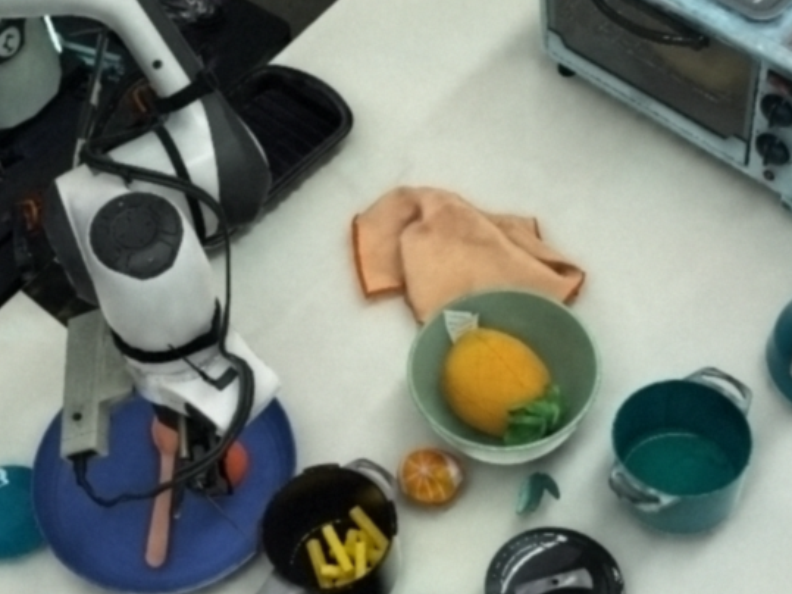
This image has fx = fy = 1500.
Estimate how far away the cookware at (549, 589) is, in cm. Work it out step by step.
True size ≈ 11.3 cm
Edges: (484, 589), (624, 589)
Size in pixels = 624 - 484 = 140 px
Distance = focal length * true size / size in pixels = 1500 * 11.3 / 140 = 121.1 cm
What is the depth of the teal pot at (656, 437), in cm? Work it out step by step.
True size ≈ 13.2 cm
Edges: (676, 533), (685, 377)
Size in pixels = sqrt((685 - 676)^2 + (533 - 377)^2) = 156 px
Distance = focal length * true size / size in pixels = 1500 * 13.2 / 156 = 126.9 cm
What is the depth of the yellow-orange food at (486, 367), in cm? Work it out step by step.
True size ≈ 8.4 cm
Edges: (456, 413), (508, 335)
Size in pixels = sqrt((508 - 456)^2 + (413 - 335)^2) = 94 px
Distance = focal length * true size / size in pixels = 1500 * 8.4 / 94 = 134.0 cm
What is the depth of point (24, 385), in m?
1.510
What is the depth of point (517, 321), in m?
1.384
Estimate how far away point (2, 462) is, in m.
1.460
